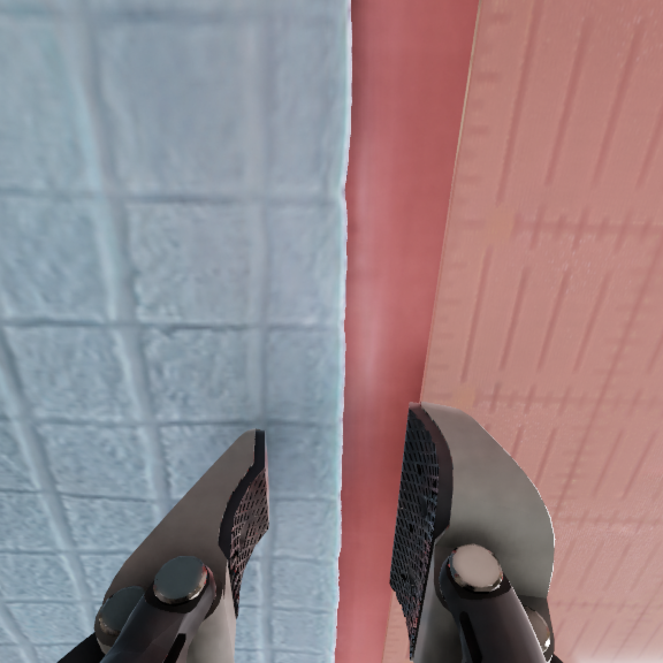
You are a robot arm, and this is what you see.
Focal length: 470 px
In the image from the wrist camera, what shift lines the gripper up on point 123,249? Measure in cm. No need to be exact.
5 cm left and 5 cm up
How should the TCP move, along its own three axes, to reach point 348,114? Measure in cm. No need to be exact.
0 cm right, 8 cm up and 1 cm forward
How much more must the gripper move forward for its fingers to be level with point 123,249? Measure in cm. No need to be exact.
around 1 cm
